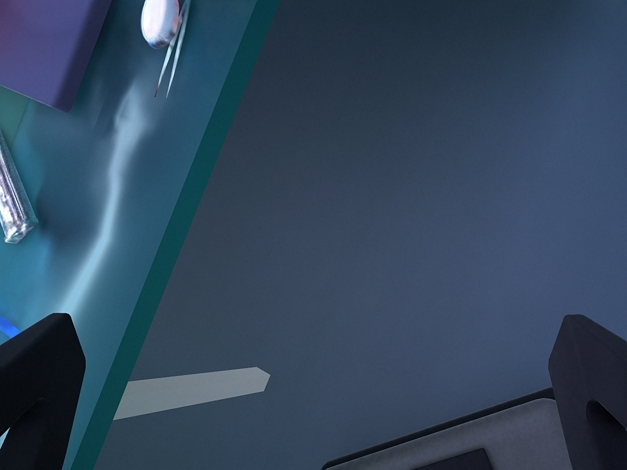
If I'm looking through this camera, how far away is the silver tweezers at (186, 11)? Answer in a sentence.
I'd estimate 55.6 cm.
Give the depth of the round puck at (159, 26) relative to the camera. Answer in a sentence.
I'd estimate 54.4 cm.
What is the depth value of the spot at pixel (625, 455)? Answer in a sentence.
The depth is 8.9 cm.
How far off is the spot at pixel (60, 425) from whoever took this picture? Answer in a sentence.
The spot at pixel (60, 425) sits about 9.6 cm away.
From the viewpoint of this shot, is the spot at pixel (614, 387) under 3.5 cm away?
nope
